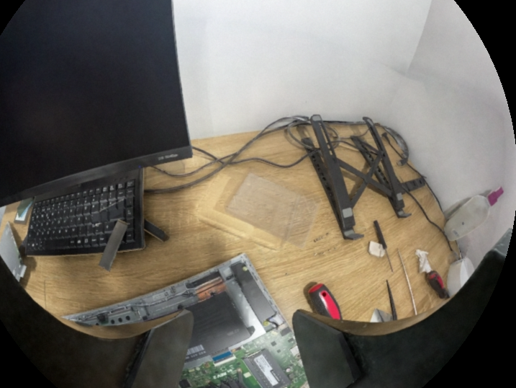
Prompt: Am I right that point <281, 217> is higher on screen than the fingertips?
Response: Yes.

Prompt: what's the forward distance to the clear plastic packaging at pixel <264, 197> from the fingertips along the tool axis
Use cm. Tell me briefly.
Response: Looks like 22.6 centimetres.

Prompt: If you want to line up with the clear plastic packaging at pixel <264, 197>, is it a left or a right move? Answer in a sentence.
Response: I'm going with right.

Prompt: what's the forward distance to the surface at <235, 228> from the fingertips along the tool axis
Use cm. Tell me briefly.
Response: 18.5 centimetres forward.

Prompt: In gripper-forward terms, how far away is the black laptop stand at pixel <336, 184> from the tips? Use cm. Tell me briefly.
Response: 20.8 centimetres along the approach axis.

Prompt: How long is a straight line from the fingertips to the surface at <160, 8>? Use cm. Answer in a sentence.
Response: It's 24.7 centimetres.

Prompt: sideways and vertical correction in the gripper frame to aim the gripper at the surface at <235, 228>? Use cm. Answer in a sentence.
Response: The gripper should go 0.7 centimetres left and 4.2 centimetres down.

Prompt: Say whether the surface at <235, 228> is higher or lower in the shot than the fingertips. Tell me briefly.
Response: In the shot, the surface at <235, 228> appears higher than the fingertips.

